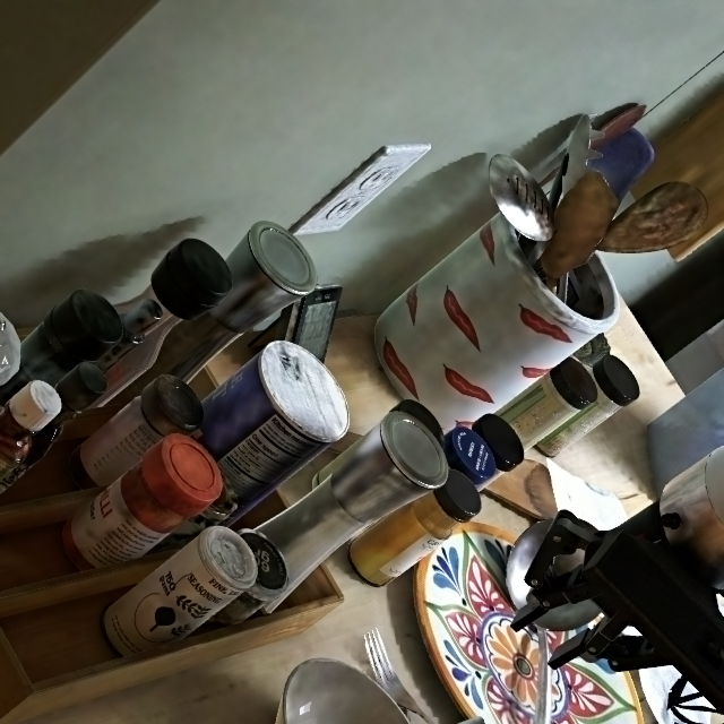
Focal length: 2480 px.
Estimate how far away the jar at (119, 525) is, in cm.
174.3
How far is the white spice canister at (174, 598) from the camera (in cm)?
173.0
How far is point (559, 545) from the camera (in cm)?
174.7
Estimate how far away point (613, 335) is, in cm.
256.2
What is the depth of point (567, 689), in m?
2.09
